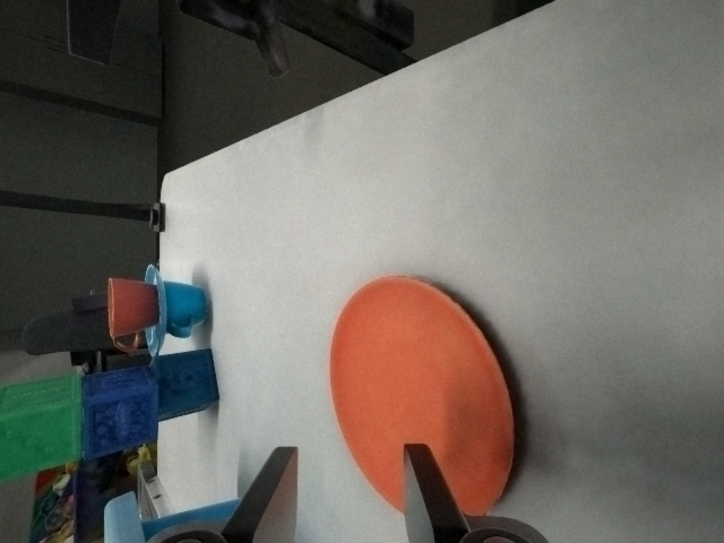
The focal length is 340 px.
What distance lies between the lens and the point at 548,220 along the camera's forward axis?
0.105m

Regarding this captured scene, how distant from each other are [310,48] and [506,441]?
185.8 cm

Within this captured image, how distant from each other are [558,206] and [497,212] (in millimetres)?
19

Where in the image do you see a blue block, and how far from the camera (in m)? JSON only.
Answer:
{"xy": [134, 402], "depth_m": 0.297}

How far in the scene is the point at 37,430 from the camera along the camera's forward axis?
25.8 cm

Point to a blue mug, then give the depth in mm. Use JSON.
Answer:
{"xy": [182, 300], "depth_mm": 353}

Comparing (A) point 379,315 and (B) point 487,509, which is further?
(A) point 379,315

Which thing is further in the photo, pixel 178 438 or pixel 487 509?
pixel 178 438

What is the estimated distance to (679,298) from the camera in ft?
0.270

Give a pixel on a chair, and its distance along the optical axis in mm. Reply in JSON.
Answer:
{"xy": [43, 329], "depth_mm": 1441}

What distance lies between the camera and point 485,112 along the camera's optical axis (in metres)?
0.120

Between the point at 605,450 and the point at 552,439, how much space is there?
0.045ft

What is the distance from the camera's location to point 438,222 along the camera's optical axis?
13.6 centimetres

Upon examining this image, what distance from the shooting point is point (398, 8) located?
8.77 inches

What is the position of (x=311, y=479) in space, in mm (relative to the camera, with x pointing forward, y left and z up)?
(212, 31, -130)

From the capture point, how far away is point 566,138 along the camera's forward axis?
10.1 cm

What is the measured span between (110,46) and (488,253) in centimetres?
31.2

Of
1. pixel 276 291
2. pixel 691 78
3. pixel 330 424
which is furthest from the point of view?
pixel 276 291

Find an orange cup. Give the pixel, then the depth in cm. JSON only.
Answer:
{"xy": [131, 310], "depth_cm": 32.2}

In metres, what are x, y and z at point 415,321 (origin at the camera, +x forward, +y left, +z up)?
(0.142, -0.022, -0.021)

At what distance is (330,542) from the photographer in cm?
19.7
